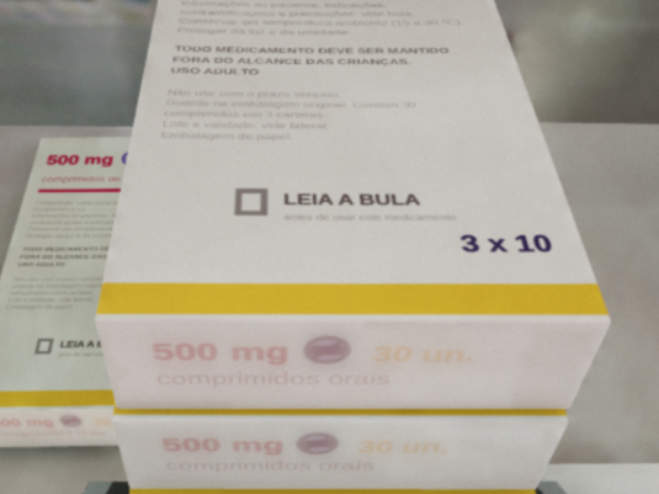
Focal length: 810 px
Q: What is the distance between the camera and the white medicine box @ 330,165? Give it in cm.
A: roughly 13.2 cm
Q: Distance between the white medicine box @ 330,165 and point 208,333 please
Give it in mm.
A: roughly 37 mm
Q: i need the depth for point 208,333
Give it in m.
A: roughly 0.110 m
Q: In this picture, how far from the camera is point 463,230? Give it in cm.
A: roughly 12.3 cm
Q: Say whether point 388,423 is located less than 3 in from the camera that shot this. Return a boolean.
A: false
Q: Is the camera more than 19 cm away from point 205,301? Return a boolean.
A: false
